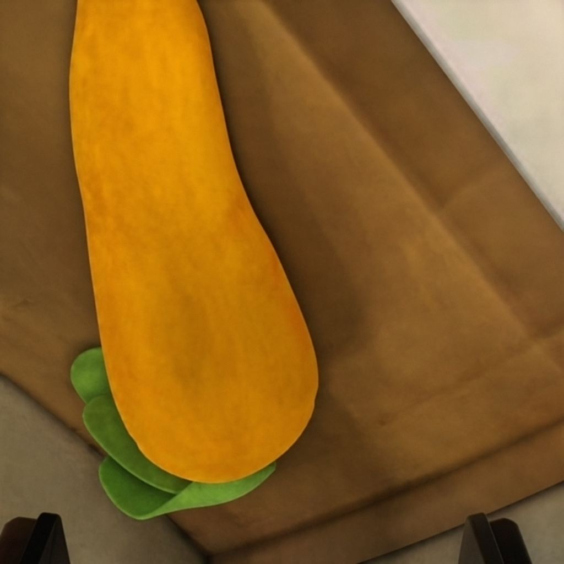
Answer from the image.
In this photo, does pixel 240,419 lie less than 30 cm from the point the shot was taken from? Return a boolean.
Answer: True
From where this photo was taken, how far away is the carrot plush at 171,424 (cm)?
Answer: About 12.8 cm.
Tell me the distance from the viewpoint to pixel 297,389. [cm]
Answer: About 13.2 cm.
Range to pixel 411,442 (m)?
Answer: About 0.168 m.
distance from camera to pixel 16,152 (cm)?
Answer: About 14.5 cm.
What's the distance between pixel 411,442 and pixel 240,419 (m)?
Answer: About 0.058 m.
